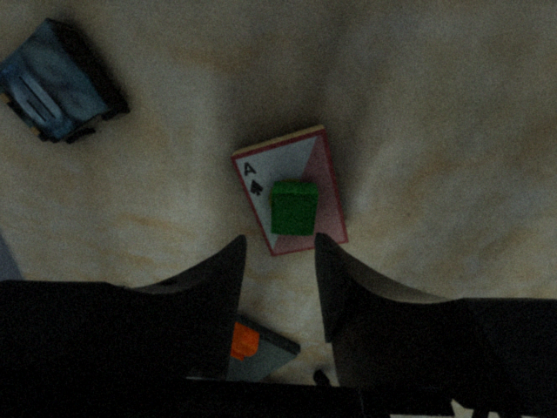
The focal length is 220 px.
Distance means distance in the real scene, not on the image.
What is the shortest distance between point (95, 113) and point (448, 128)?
23.6 centimetres

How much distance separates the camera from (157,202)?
19.5 centimetres

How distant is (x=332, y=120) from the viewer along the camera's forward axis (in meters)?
0.154

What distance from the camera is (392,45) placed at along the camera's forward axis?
13.2 cm

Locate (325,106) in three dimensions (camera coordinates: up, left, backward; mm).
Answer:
(70, -32, -150)

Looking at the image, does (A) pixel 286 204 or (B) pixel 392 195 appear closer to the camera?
(A) pixel 286 204

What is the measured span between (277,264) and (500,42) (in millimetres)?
222

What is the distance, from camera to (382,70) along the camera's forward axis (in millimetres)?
138

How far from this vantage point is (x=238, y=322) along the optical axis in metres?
0.257

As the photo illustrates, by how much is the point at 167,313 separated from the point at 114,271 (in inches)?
9.61

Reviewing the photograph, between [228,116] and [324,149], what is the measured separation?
7.2 cm

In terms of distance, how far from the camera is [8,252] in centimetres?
27.8

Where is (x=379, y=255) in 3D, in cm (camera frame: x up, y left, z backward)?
(-4.4, -9.7, -21.0)

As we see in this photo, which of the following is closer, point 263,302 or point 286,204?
point 286,204

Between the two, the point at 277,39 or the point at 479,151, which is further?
the point at 479,151

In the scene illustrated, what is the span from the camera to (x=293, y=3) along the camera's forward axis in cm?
12.5

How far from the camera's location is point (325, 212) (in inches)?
6.51
